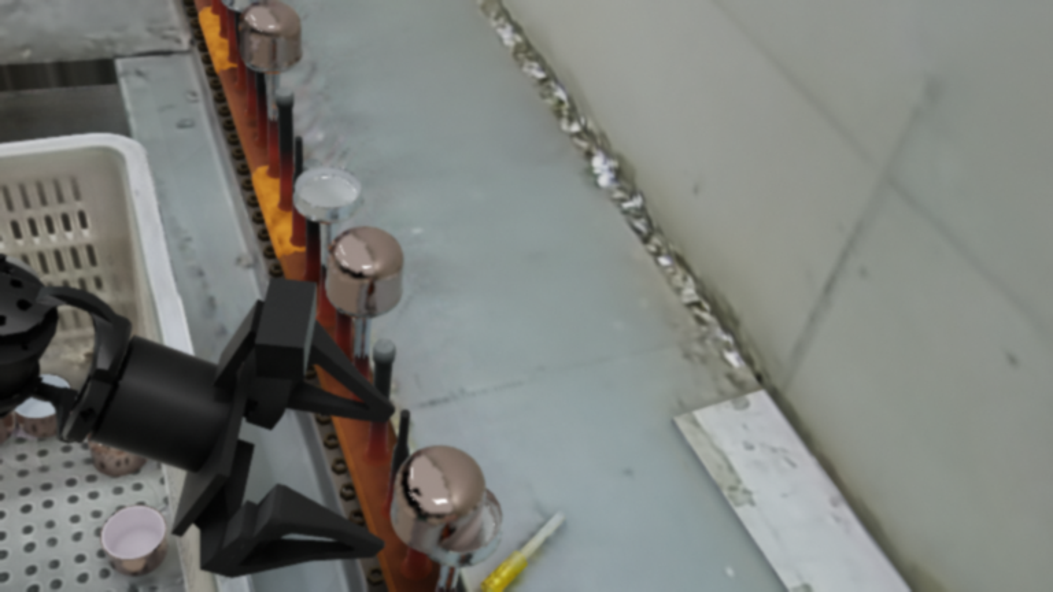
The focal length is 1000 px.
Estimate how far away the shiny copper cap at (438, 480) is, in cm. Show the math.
Physical span ~ 5.6 cm
Edges: (438, 445), (438, 545)
Span in the image = 545 - 445 = 100 px
Distance from the camera = focal length * physical span / span in the image = 1000 * 5.6 / 100 = 56.0 cm
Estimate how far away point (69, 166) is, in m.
0.86
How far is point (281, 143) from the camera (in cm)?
91.3
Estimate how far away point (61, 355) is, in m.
0.99
